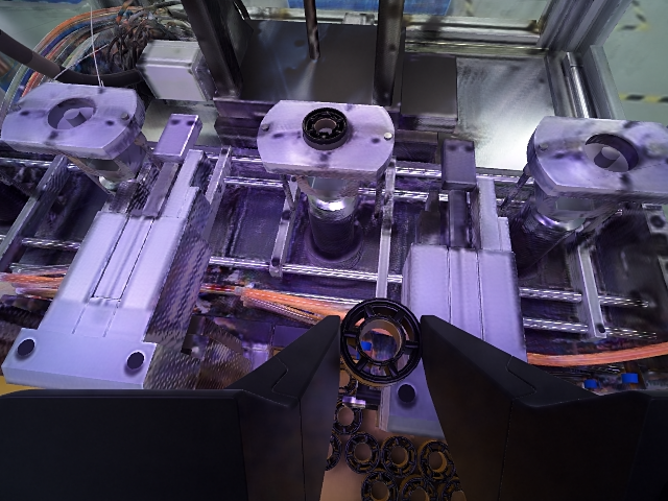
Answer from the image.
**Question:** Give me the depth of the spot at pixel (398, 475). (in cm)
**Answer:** 23.8 centimeters from the camera.

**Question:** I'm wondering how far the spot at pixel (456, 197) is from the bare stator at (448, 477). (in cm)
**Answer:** That's roughly 19.5 centimeters.

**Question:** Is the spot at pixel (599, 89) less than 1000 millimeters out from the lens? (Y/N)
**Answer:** Y

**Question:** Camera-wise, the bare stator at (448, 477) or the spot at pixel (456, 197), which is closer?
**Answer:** Pretty sure it's the spot at pixel (456, 197).

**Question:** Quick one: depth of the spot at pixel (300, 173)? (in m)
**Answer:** The spot at pixel (300, 173) sits about 0.196 meters away.

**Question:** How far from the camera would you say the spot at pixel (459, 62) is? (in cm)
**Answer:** Roughly 72.1 centimeters from the viewpoint.

